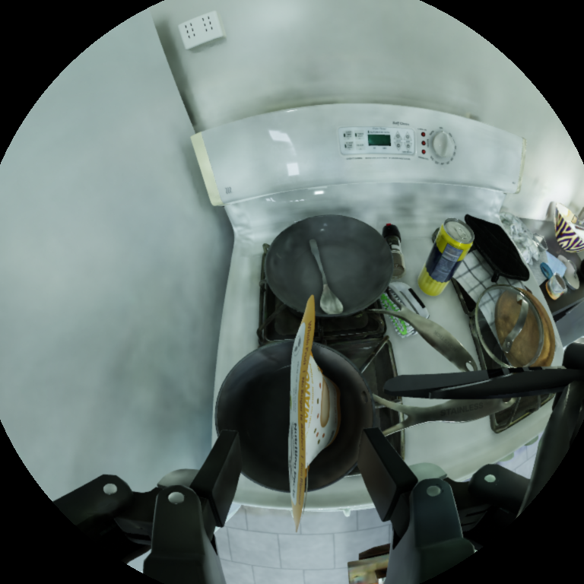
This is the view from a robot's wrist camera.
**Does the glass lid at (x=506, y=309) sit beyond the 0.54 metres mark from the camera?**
Nope.

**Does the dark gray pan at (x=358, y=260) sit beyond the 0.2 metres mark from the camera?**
Yep.

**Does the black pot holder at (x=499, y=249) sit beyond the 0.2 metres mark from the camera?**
Yep.

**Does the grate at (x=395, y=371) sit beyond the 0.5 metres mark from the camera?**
Nope.

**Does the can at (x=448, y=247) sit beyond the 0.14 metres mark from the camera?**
Yep.

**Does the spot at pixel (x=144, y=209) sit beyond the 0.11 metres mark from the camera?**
Yep.

